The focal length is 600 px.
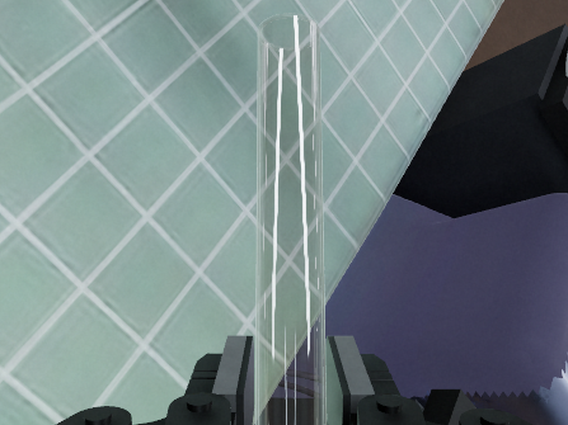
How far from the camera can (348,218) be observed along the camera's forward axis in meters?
0.378

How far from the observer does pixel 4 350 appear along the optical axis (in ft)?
0.752

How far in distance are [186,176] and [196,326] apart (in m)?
0.076

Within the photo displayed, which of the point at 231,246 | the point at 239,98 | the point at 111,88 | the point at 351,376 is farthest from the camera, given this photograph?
the point at 239,98

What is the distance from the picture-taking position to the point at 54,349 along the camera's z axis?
0.793ft

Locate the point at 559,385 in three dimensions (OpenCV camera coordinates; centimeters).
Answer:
(20.8, 13.1, 45.2)

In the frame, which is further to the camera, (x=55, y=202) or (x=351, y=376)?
(x=55, y=202)

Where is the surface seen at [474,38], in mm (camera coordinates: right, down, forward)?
(166, -151, 537)

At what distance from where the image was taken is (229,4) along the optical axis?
353 mm

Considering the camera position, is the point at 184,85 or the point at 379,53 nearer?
the point at 184,85

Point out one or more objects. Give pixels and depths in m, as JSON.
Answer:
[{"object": "glass test tube", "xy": [299, 265], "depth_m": 0.157}]

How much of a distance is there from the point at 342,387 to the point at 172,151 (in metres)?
0.204

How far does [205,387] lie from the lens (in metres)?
0.132

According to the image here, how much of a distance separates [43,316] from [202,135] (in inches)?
4.97

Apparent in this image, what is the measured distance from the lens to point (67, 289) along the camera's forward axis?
252mm

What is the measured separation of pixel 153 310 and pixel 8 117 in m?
0.105

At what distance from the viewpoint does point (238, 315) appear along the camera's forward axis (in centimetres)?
30.6

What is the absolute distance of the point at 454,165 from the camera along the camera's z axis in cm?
70.6
